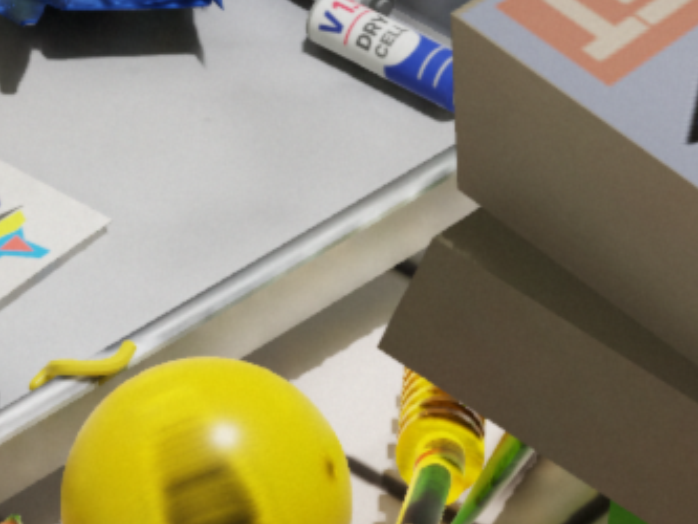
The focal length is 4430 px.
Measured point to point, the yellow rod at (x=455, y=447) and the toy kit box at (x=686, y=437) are 0.15 meters apart.
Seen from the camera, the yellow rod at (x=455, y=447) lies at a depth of 0.95 meters.
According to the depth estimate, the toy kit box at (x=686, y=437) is 0.80 meters from the camera.
